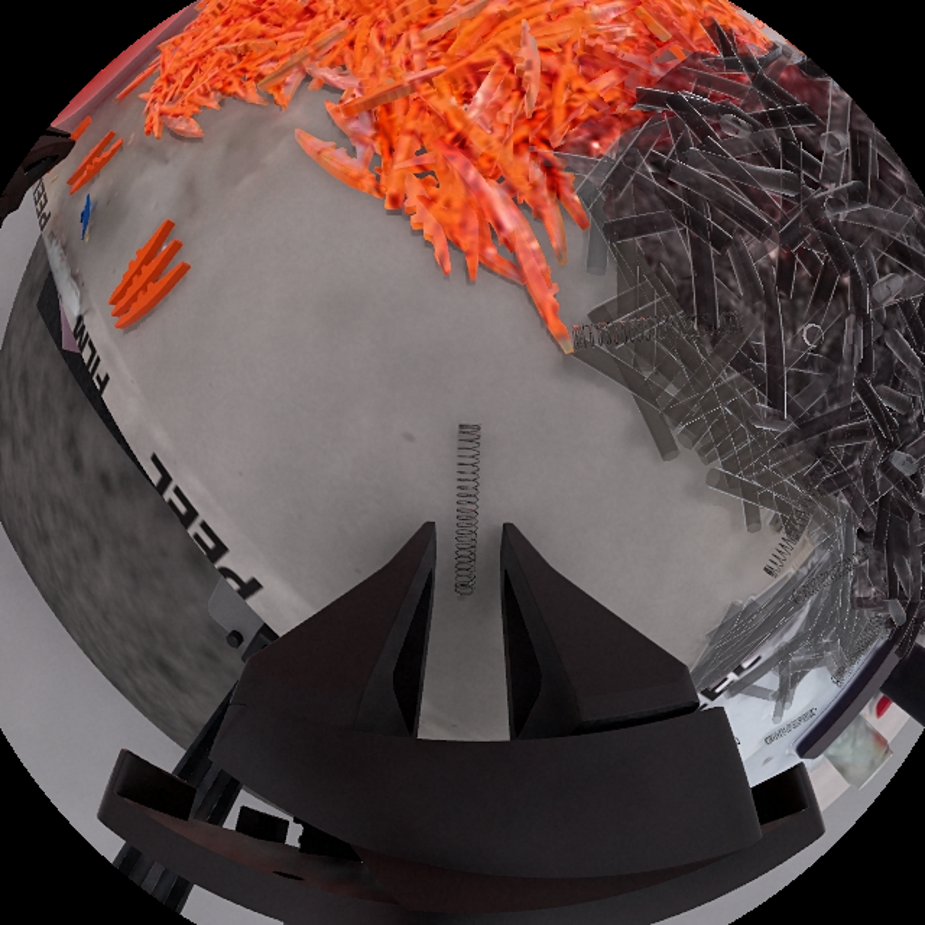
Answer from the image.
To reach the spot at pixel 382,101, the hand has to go left.
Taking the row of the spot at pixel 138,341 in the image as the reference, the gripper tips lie below it.
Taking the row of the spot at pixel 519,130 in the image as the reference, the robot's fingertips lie below it.
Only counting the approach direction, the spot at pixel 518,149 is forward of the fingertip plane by 0.039m.
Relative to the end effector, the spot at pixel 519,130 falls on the right.
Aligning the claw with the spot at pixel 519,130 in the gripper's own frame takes 0.016m right and 0.131m up.
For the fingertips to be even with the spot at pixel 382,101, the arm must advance 0.051m.
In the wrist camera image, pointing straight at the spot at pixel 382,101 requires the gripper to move up.
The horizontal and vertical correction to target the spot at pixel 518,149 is 0.015m right and 0.122m up.
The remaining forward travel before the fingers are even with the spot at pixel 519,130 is 0.044m.
